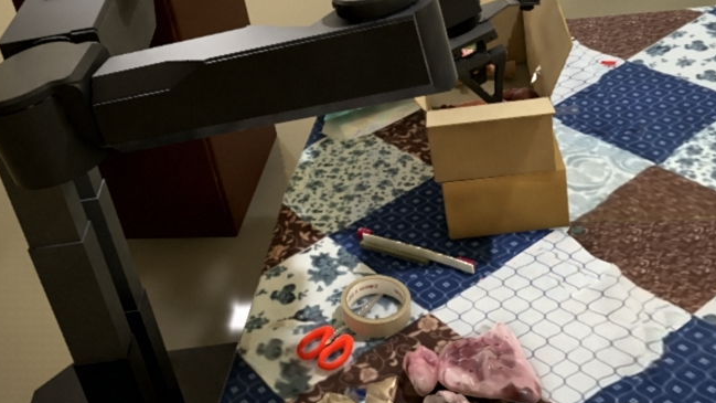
- If you stretched a string from the brown cardboard box at (517, 201) straight to the scissors at (338, 343), how long would it be?
- 11.3 inches
- How much is the width of the tape roll at (404, 297)?
- 3.2 inches
- Estimate depth: the brown cardboard box at (517, 201).
- 45.8 inches
- Please give distance of the tape roll at (404, 297) from the pink-tipped thin stick at (365, 234).
- 5.4 inches
- Of the pink crumpled bag and the pink-tipped thin stick, which sits deeper in the scene?
- the pink-tipped thin stick
